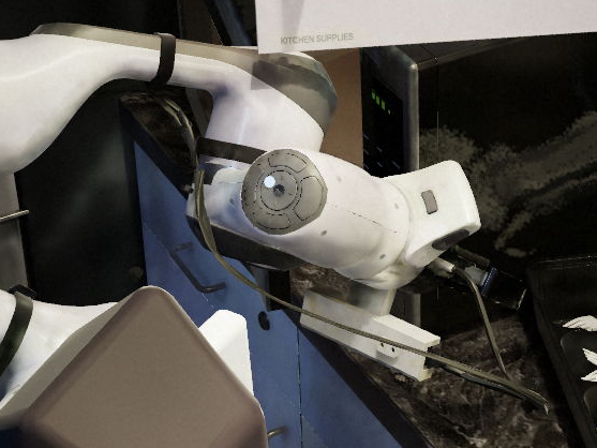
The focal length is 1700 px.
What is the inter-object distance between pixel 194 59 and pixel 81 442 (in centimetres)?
76.1

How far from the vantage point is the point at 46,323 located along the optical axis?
1.178m

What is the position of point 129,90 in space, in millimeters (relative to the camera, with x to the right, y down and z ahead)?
(-141, -111, 1409)

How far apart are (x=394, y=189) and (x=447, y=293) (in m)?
0.358

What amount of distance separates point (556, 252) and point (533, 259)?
0.097ft

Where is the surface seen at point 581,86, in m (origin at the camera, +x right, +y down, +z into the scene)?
(0.281, -0.137, 1.685)

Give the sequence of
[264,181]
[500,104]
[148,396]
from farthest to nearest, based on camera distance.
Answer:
[500,104] → [264,181] → [148,396]

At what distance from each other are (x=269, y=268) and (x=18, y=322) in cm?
31.1

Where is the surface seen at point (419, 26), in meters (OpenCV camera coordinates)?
(0.097, -0.158, 1.355)

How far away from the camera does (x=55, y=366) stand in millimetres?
691

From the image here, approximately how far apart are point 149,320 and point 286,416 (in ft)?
4.500

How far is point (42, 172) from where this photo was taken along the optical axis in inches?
88.62

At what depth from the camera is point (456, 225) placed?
1.397 metres

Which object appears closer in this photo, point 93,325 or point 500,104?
point 93,325

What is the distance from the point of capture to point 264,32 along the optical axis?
4.421 feet

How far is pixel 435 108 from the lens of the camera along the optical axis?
5.288 ft

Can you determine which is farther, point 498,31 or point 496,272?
point 496,272

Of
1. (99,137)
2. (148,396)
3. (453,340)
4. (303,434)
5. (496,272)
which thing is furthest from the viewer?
(99,137)

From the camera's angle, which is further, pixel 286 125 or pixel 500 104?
pixel 500 104

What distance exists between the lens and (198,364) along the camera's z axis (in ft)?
2.232

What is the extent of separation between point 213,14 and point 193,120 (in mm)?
383

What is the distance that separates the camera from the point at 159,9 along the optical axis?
7.259 ft

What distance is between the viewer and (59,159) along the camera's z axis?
225.4cm
